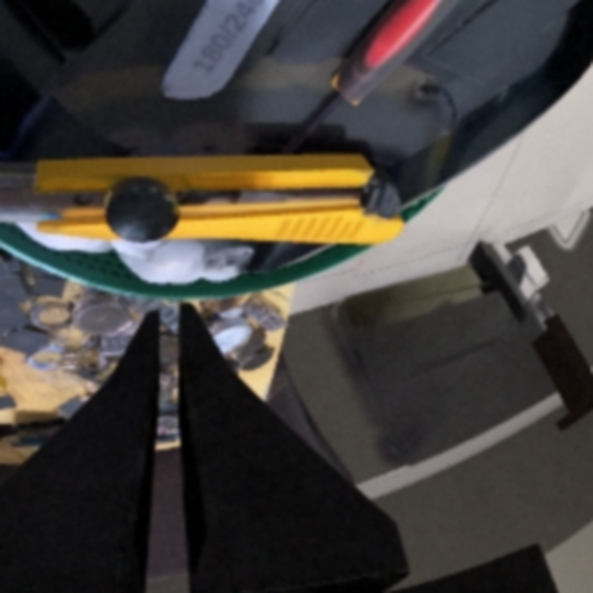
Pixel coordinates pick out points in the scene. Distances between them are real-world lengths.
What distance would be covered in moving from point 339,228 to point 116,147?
3.71 inches

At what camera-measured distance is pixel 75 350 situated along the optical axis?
0.35 metres

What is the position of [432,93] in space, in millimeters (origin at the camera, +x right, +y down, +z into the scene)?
(61, -82, 185)

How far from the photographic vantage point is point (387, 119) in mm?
191

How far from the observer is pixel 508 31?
16.1cm

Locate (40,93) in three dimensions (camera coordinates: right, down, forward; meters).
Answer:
(-0.081, -0.063, 0.125)

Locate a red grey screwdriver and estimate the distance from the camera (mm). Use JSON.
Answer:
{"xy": [392, 49], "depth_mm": 147}

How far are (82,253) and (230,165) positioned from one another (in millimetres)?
93

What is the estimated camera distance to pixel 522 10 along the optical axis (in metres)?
0.15

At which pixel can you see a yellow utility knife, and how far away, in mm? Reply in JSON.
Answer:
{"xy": [288, 207], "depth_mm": 177}

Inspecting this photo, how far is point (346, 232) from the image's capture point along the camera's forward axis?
0.20 m

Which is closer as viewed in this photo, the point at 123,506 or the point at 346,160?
the point at 123,506

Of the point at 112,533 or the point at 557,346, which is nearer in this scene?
the point at 112,533

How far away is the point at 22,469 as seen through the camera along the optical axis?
0.05 meters

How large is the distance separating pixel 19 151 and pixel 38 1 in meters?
0.05

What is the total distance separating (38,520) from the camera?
0.04m

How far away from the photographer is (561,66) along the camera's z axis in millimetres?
176

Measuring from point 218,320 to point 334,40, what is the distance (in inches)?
9.74

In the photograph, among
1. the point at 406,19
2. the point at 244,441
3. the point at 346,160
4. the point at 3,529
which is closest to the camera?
the point at 3,529
